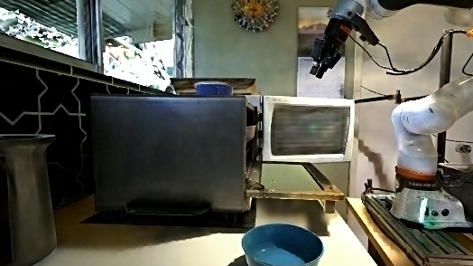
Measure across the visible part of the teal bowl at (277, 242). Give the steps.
Real size ≈ 10.0 cm
Edges: (245, 254), (322, 254)
Apparent size = 322 - 245 = 77 px
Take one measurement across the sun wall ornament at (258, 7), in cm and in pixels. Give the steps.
Real size ≈ 28.0 cm
Edges: (232, 1), (276, 12)
Apparent size = sqrt((276 - 232)^2 + (12 - 1)^2) = 45 px
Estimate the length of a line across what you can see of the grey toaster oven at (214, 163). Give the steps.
Real size ≈ 22.4 cm
Edges: (214, 211), (215, 95)
Apparent size = sqrt((215 - 214)^2 + (211 - 95)^2) = 116 px
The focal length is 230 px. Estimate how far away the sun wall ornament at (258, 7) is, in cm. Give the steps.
Depth = focal length * real size / apparent size = 230 * 28.0 / 45 = 143.1 cm
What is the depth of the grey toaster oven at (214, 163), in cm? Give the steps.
Depth = focal length * real size / apparent size = 230 * 22.4 / 116 = 44.4 cm
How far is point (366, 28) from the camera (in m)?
0.659
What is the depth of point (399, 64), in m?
1.521
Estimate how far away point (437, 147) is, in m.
1.079
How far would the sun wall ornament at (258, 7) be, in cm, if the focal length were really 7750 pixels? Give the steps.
Depth = focal length * real size / apparent size = 7750 * 28.0 / 45 = 4822.2 cm
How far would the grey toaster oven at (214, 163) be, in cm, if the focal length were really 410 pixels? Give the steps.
Depth = focal length * real size / apparent size = 410 * 22.4 / 116 = 79.2 cm
